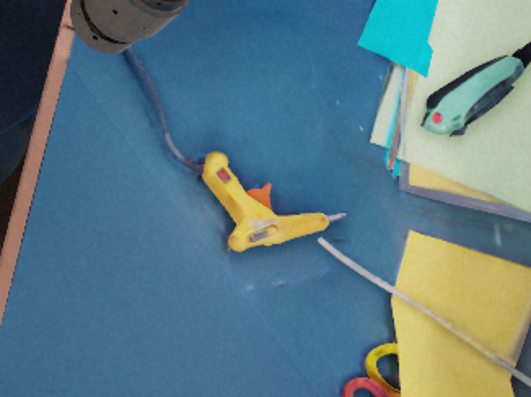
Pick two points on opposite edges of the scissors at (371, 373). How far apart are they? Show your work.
Physical span ≈ 4.3 cm
Endpoints: (371, 350), (371, 392)
Span in pixels = 392 − 350 = 42 px
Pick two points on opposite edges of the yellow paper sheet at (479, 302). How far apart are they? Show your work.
Physical span ≈ 14.4 cm
Endpoints: (397, 275), (530, 320)
Span in pixels = √((530 − 397)² + (320 − 275)²) = 140 px
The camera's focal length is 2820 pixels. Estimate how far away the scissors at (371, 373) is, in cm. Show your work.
Depth = focal length × physical span / span in pixels = 2820 × 4.3 / 42 = 288.7 cm
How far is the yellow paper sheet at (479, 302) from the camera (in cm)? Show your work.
Depth = focal length × physical span / span in pixels = 2820 × 14.4 / 140 = 290.1 cm
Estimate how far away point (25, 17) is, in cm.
336.9
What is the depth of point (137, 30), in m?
2.406
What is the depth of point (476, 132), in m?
2.916
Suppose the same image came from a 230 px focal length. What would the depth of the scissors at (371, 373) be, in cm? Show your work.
Depth = focal length × physical span / span in pixels = 230 × 4.3 / 42 = 23.5 cm
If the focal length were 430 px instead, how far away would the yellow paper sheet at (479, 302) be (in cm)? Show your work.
Depth = focal length × physical span / span in pixels = 430 × 14.4 / 140 = 44.2 cm
